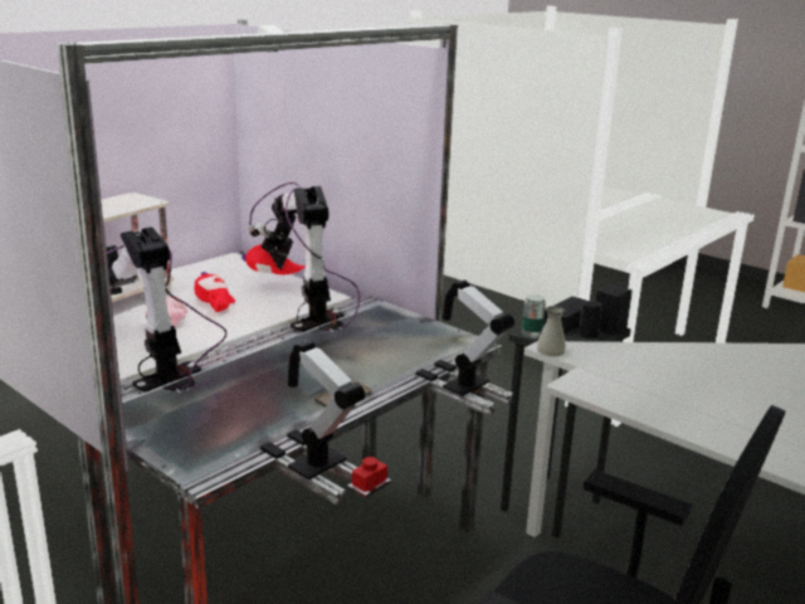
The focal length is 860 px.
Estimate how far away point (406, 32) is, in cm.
252.5
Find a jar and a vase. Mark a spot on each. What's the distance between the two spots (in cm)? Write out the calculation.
Jar: pixel (535, 310), depth ≈ 290.4 cm
Vase: pixel (552, 341), depth ≈ 280.8 cm
Offset across the image ≈ 11.1 cm
Depth offset = 290.4 − 280.8 = 9.6 cm
Straight-line distance = √(offset across the image² + depth offset²) = √(11.1² + 9.6²) = 14.7 cm
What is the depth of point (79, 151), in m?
1.862
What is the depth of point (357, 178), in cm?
310.1
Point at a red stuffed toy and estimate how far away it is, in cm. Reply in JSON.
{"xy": [263, 258], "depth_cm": 316.1}
